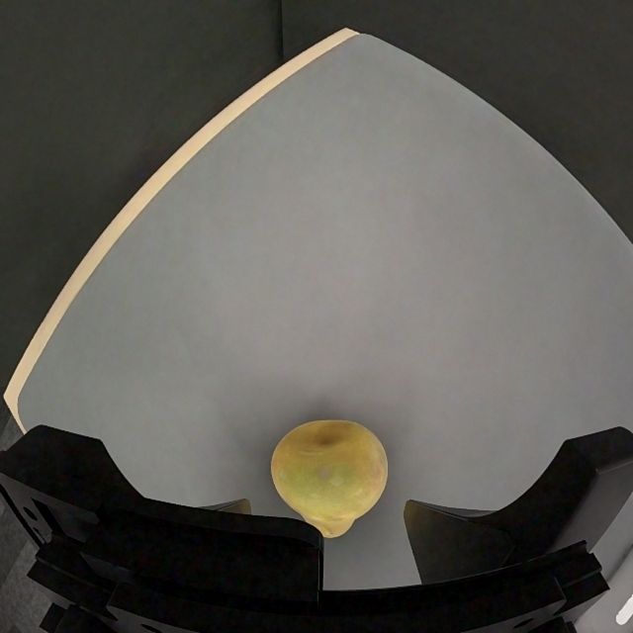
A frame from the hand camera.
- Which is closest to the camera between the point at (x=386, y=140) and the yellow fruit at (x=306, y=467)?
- the yellow fruit at (x=306, y=467)
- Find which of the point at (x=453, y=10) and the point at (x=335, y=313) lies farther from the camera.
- the point at (x=453, y=10)
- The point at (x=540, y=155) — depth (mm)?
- roughly 260 mm
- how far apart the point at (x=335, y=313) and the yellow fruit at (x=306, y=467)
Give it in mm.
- roughly 115 mm
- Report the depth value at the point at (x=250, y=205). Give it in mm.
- roughly 255 mm
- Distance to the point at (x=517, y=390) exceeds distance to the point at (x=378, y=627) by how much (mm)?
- roughly 208 mm
